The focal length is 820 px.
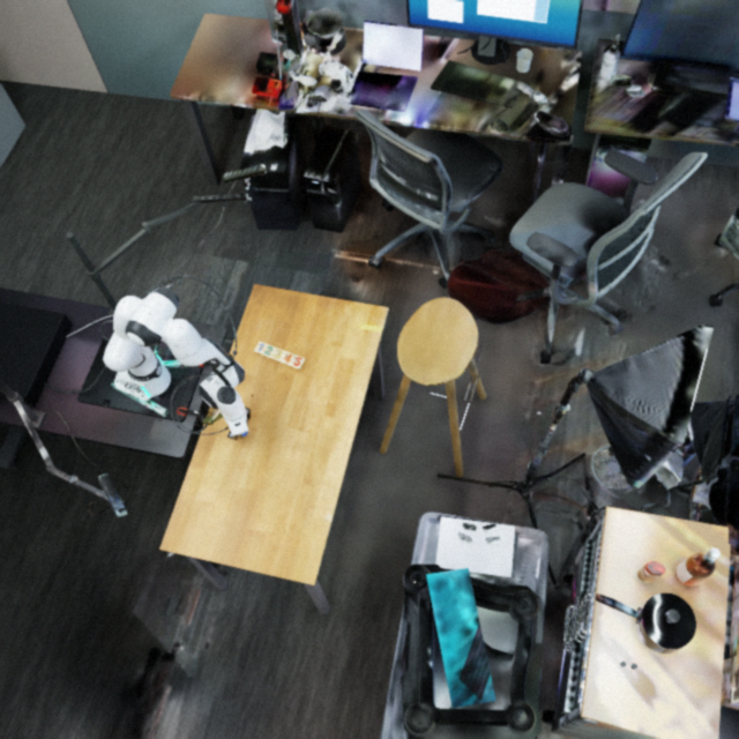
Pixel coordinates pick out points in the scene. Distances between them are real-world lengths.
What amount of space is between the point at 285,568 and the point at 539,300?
201.3cm

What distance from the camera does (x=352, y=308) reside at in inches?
136.90

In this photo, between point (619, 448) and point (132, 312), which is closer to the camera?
point (619, 448)

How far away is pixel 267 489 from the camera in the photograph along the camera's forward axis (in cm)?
312.7

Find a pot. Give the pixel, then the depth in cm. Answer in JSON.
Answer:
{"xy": [622, 607], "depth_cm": 259.5}

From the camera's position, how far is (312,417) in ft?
10.677

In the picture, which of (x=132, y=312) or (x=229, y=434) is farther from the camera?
(x=229, y=434)

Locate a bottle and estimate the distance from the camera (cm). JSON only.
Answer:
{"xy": [704, 567], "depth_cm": 255.9}

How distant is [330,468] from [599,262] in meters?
1.508

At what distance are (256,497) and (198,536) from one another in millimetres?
257

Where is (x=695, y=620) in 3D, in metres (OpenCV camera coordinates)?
(1.025, 0.789, 2.590)

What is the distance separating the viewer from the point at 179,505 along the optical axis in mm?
3117

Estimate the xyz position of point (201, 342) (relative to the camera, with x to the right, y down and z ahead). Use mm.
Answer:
(-571, -92, 2802)

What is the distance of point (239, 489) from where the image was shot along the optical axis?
10.279ft

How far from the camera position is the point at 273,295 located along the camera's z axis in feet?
11.591

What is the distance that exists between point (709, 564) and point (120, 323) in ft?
6.733

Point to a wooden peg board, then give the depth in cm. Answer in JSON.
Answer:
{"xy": [295, 363], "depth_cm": 335.9}

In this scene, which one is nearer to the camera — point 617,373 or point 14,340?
point 617,373

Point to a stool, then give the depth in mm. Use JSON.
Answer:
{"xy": [424, 341], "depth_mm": 3348}

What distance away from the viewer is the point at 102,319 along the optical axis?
11.517 feet

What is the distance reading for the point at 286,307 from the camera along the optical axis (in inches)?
137.76

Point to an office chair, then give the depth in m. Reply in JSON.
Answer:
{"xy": [552, 240], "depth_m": 3.595}
